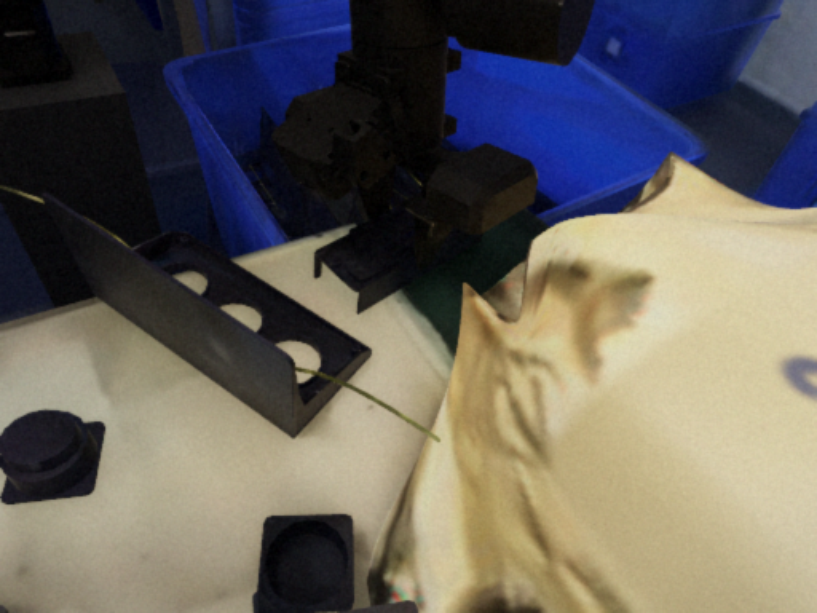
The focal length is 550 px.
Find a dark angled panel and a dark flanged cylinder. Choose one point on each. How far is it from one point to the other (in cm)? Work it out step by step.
Dark angled panel: at (195, 315), depth ~ 29.1 cm
Dark flanged cylinder: at (56, 450), depth ~ 27.5 cm
Gap across the image ~ 9.2 cm
Depth gap = 29.1 - 27.5 = 1.6 cm
Distance = sqrt(gap across the image**2 + depth gap**2) = sqrt(9.2**2 + 1.6**2) = 9.3 cm
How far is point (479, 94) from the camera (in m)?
1.018
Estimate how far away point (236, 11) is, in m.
1.002
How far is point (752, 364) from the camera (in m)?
0.189
